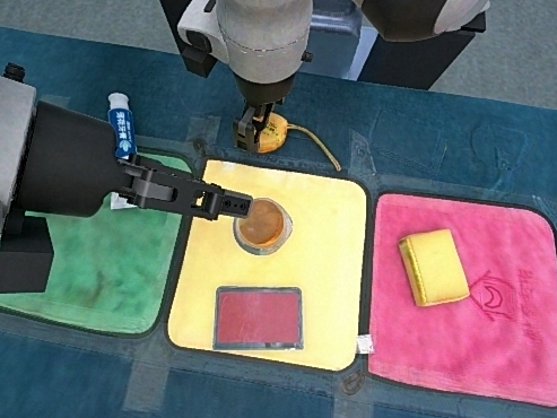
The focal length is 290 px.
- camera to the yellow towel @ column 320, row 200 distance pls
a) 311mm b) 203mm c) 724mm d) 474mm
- d) 474mm
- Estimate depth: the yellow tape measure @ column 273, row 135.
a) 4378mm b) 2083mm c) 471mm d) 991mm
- c) 471mm
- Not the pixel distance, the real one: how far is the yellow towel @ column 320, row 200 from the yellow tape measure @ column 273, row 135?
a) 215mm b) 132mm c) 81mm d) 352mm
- b) 132mm
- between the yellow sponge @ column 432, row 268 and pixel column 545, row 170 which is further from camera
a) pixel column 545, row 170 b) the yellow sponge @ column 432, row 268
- a) pixel column 545, row 170
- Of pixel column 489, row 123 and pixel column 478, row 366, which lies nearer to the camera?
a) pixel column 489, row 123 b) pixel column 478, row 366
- b) pixel column 478, row 366
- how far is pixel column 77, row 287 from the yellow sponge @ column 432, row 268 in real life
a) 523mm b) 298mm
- a) 523mm
